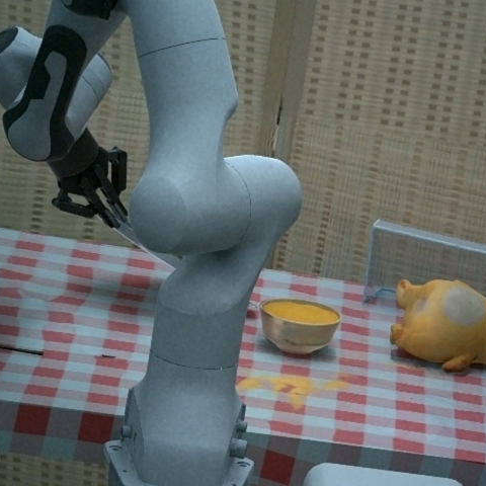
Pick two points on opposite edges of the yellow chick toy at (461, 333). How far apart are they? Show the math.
True size ~ 12.8 cm
Opposite edges: (447, 372), (478, 292)
Apparent size = sqrt((478 - 447)**2 + (372 - 292)**2) = 86 px
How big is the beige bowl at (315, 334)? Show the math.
True size ~ 10.4 cm
Opposite edges: (261, 320), (334, 331)
Apparent size = sqrt((334 - 261)**2 + (331 - 320)**2) = 74 px
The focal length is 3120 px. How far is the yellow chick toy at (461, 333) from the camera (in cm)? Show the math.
Depth = focal length * true size / apparent size = 3120 * 12.8 / 86 = 464.4 cm
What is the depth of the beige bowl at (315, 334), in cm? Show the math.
Depth = focal length * true size / apparent size = 3120 * 10.4 / 74 = 438.5 cm
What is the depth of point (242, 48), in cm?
490.1
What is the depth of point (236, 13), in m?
4.889
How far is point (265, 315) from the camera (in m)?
4.365
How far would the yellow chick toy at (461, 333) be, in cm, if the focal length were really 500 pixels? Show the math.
Depth = focal length * true size / apparent size = 500 * 12.8 / 86 = 74.4 cm
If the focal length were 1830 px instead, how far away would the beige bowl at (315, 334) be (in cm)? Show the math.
Depth = focal length * true size / apparent size = 1830 * 10.4 / 74 = 257.2 cm
